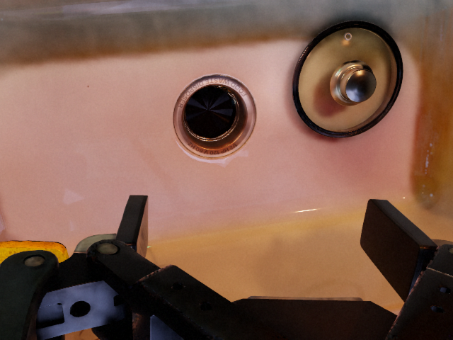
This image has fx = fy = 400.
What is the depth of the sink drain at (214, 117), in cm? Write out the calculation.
True size: about 11.3 cm
Edges: (214, 75), (214, 157)
Apparent size = 157 - 75 = 82 px
Depth = focal length * true size / apparent size = 400 * 11.3 / 82 = 55.1 cm
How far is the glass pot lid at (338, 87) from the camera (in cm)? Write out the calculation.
True size: about 15.5 cm
Edges: (304, 122), (390, 36)
Apparent size = sqrt((390 - 304)^2 + (122 - 36)^2) = 122 px
Depth = focal length * true size / apparent size = 400 * 15.5 / 122 = 50.8 cm
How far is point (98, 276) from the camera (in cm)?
11.0
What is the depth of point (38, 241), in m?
0.399
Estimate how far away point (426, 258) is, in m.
0.125
